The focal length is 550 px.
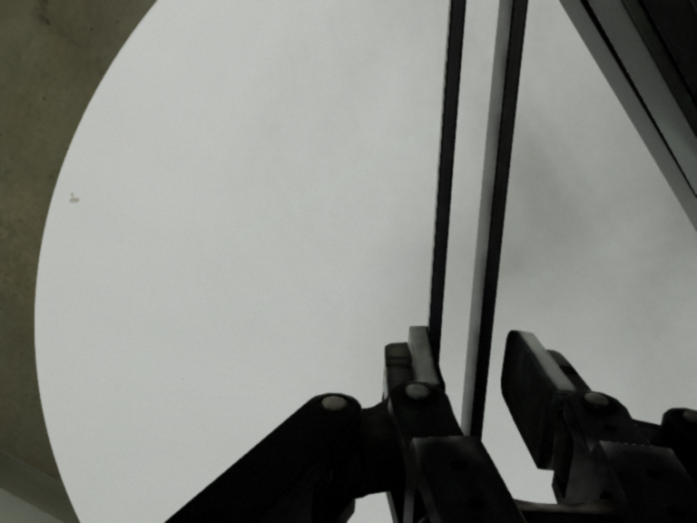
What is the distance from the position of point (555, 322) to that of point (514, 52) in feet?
1.012

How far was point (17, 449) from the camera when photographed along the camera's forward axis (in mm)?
1463

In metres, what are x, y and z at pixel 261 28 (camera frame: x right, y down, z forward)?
(-0.057, -0.154, 0.366)

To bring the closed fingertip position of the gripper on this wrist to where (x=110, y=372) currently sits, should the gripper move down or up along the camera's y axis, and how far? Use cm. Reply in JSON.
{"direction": "down", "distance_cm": 6.5}

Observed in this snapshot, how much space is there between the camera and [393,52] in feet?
1.175

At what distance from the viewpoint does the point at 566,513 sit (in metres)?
0.090

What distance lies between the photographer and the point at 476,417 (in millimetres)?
155

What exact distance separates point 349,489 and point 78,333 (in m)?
0.415

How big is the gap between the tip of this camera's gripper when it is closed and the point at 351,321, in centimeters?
25.8

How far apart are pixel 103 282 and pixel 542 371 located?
1.288ft

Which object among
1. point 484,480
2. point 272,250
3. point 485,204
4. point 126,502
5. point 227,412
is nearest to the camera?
point 484,480

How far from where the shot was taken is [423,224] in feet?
1.280

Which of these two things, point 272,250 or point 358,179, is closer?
point 358,179

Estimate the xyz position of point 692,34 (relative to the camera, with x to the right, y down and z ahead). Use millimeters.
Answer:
(92, -61, 148)

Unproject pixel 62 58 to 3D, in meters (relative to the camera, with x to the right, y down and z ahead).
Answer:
(-0.579, -0.410, 1.118)

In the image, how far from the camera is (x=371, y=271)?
0.407 m

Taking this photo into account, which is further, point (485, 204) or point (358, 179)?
point (358, 179)

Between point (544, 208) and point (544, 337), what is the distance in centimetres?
9.6

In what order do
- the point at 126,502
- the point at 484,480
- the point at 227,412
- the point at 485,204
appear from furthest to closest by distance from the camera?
the point at 126,502 > the point at 227,412 > the point at 485,204 > the point at 484,480

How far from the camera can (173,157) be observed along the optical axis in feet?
1.319

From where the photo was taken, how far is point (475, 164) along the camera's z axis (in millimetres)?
372

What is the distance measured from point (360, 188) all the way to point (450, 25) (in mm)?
263

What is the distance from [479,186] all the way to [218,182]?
0.611 feet

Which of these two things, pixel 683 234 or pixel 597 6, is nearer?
pixel 597 6

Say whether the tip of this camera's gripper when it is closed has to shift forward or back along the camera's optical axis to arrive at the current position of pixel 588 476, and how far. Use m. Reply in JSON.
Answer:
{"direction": "back", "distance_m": 0.064}

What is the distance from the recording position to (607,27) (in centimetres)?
16.2

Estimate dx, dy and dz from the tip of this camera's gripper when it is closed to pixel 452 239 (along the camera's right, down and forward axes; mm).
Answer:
(39, -45, 224)
